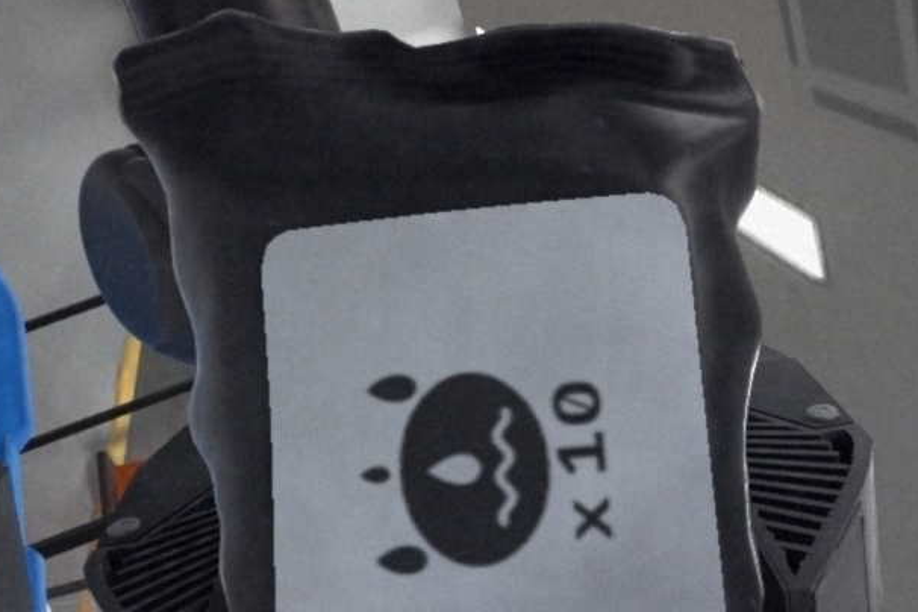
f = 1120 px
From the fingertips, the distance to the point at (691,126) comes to five centimetres.
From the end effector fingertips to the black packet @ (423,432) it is one centimetre.
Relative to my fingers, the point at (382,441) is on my left.
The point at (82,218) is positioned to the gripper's left.
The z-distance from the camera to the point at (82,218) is forty-one centimetres.
